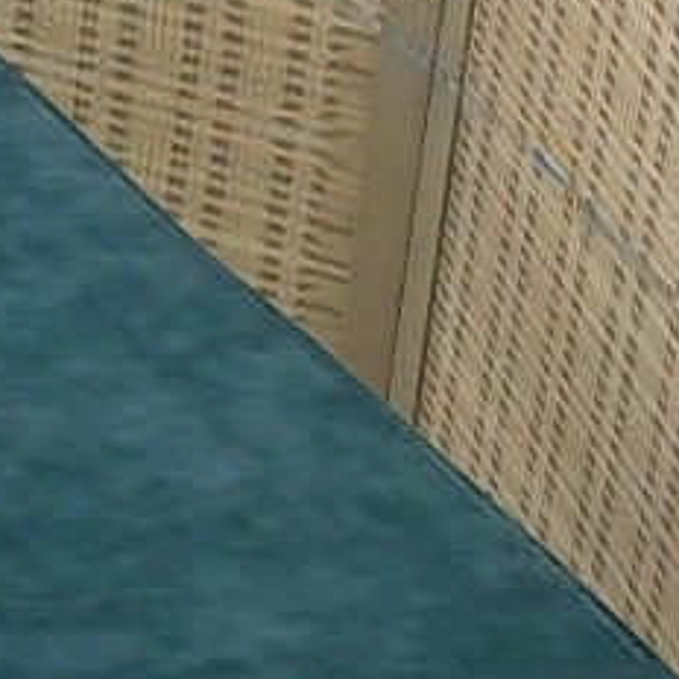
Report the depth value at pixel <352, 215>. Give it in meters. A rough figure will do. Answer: 2.9
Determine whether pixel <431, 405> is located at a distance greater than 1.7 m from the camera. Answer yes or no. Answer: yes
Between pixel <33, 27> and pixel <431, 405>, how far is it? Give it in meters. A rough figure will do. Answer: 0.3
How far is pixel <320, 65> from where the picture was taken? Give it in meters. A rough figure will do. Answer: 2.9
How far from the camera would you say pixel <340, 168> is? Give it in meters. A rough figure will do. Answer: 2.9
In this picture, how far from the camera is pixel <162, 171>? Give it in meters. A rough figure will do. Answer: 3.0
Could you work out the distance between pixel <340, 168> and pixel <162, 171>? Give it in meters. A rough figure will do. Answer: 0.1
